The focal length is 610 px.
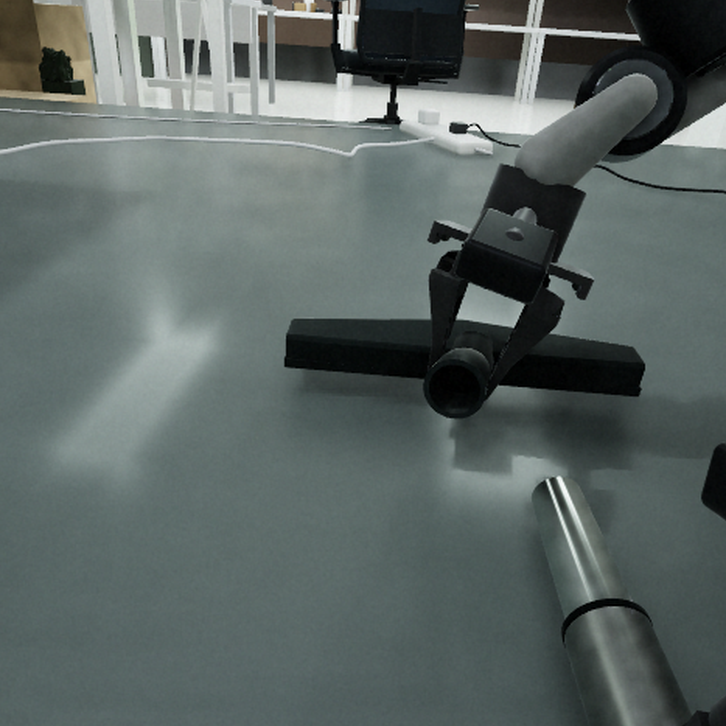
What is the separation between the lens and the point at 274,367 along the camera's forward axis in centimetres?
51.2

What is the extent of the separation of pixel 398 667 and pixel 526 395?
0.27 m

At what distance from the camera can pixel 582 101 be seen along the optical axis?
0.34 metres

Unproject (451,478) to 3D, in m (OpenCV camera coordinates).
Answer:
(0.058, 0.076, 0.401)

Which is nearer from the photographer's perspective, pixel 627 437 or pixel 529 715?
pixel 529 715

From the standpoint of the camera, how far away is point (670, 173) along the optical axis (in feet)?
4.38

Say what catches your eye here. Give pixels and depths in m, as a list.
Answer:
- white power strip (423, 129): 1.494 m
- silver metal vacuum wand (639, 715): 0.230 m

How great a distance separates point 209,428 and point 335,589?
166 millimetres

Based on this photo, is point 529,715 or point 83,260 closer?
point 529,715

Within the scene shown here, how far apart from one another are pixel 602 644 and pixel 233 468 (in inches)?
9.36

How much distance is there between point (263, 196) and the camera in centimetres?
97.8

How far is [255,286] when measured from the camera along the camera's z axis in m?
0.66

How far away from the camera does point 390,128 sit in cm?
163.0

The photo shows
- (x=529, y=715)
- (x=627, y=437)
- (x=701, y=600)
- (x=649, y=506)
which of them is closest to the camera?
(x=529, y=715)

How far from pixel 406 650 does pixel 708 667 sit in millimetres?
145

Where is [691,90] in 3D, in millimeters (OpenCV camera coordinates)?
(181, -151, 330)

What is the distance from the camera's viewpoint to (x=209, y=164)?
1.16 meters

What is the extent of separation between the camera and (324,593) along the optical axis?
317 millimetres
